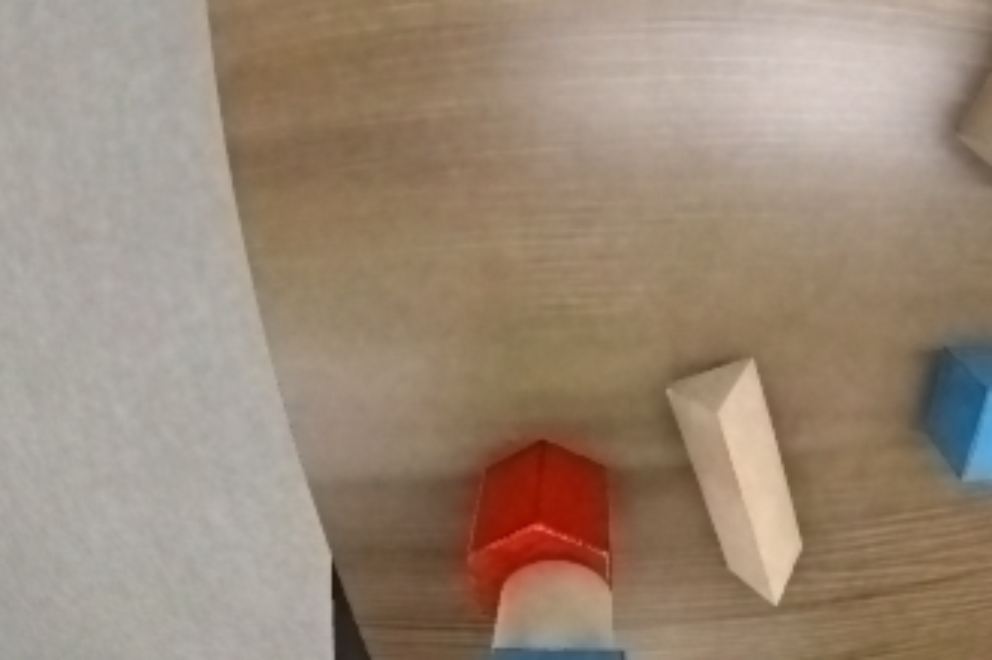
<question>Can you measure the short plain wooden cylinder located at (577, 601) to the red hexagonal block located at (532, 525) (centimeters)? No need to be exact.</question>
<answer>Around 2 cm.</answer>
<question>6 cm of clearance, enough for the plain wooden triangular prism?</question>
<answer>Yes.</answer>
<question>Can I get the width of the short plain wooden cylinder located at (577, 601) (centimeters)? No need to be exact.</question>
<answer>Around 3 cm.</answer>
